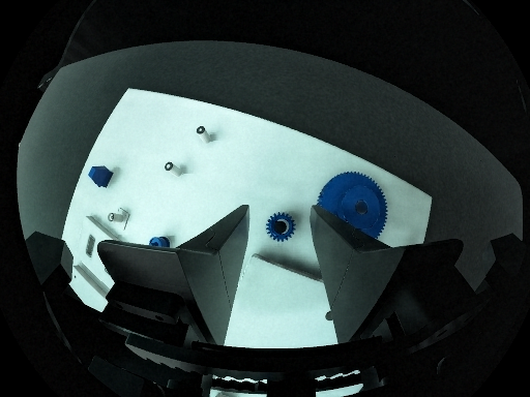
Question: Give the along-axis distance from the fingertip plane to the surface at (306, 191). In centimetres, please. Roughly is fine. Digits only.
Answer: 5

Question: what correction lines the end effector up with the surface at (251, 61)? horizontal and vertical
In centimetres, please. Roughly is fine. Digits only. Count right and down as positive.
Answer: [-3, -12]

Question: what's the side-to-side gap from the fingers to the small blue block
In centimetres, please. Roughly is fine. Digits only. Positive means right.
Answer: -17

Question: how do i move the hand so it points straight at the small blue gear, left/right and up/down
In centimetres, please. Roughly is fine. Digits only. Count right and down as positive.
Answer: [0, 2]

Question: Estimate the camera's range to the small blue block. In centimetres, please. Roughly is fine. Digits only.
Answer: 15

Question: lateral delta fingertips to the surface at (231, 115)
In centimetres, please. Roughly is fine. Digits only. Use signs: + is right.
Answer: -4

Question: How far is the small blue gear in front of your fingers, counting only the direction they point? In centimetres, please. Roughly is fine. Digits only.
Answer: 1

